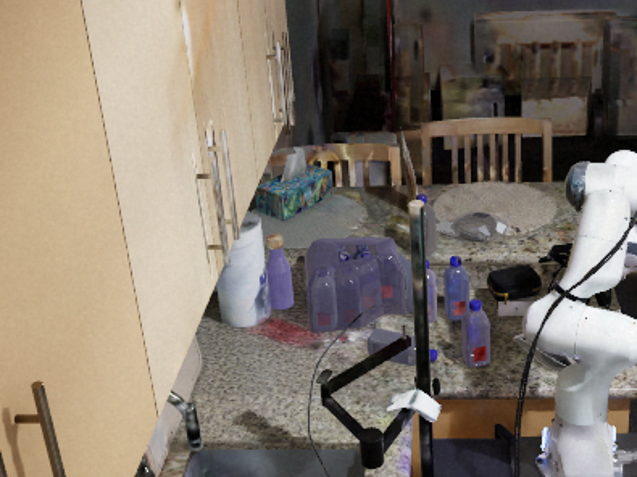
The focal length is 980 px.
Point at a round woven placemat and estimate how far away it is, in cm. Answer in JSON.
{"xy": [516, 207], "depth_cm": 304.1}
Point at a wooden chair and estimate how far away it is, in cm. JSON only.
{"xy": [318, 150], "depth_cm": 335.4}
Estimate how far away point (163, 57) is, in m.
1.488
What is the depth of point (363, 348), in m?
2.600
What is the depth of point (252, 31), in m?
2.133
